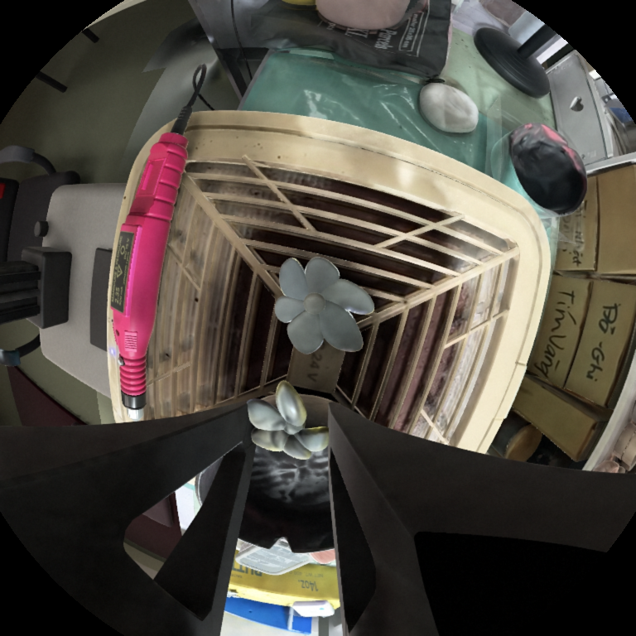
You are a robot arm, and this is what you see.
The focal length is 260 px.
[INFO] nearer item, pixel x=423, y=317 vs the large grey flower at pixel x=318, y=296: The large grey flower at pixel x=318, y=296
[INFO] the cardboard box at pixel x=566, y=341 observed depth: 148 mm
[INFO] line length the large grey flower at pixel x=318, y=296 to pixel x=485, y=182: 99 mm
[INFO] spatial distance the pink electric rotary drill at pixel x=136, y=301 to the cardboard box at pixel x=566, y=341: 297 mm
